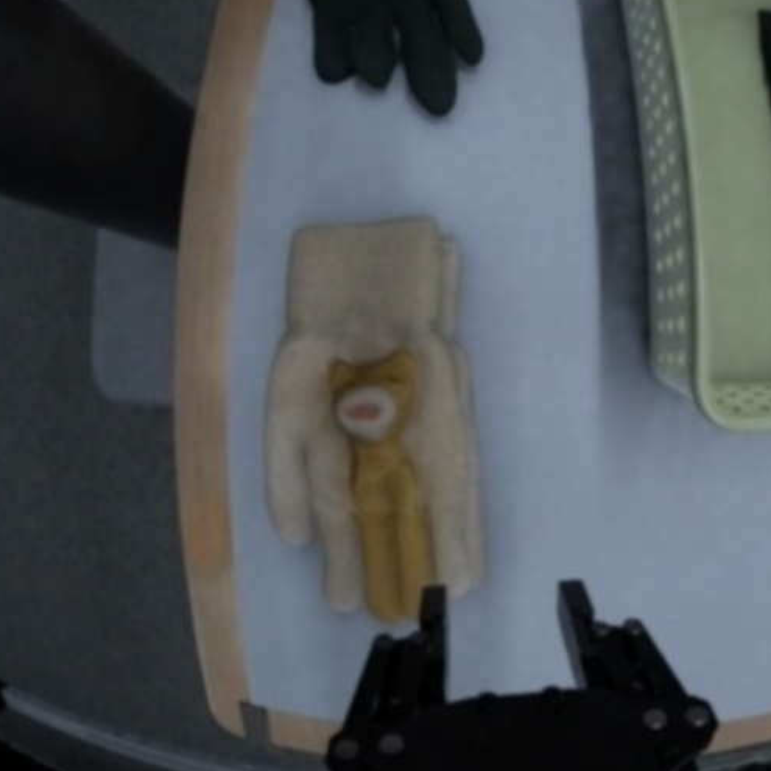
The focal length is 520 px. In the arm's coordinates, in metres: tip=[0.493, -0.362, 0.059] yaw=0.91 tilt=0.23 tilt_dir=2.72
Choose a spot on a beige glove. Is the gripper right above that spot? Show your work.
Beige glove: at (401, 480)
Spot straight below the gripper: (497, 514)
Offset right in the picture ≈ -0.041 m
Offset up in the picture ≈ 0.030 m
Picture right, in the arm's axes = (cos(yaw), sin(yaw)) = (cos(0.91), sin(0.91)) = (0.614, 0.790)
Picture up, in the arm's axes = (-sin(yaw), cos(yaw)) = (-0.790, 0.614)
Move = offset right × picture right + offset up × picture up = -0.041 × (0.614, 0.790) + 0.030 × (-0.790, 0.614) = (-0.049, -0.014) m
Target = tip + move = (0.493, -0.362) + (-0.049, -0.014) = (0.444, -0.376) m
Distance to move = √((-0.049)² + (-0.014)²) = 0.051 m
Lined up (within 0.02 m)? 0.051 ≥ 0.02, so no
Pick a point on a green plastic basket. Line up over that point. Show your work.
Green plastic basket: at (728, 246)
Spot straight below the gripper: (497, 514)
Offset right in the picture ≈ 0.131 m
Offset up in the picture ≈ 0.136 m
Picture right, in the arm's axes = (cos(yaw), sin(yaw)) = (cos(0.91), sin(0.91)) = (0.614, 0.790)
Picture up, in the arm's axes = (-sin(yaw), cos(yaw)) = (-0.790, 0.614)
Move = offset right × picture right + offset up × picture up = 0.131 × (0.614, 0.790) + 0.136 × (-0.790, 0.614) = (-0.027, 0.187) m
Target = tip + move = (0.493, -0.362) + (-0.027, 0.187) = (0.466, -0.175) m
Distance to move = √((-0.027)² + 0.187²) = 0.189 m
Lined up before moving (within 0.02 m)? 0.189 ≥ 0.02, so no
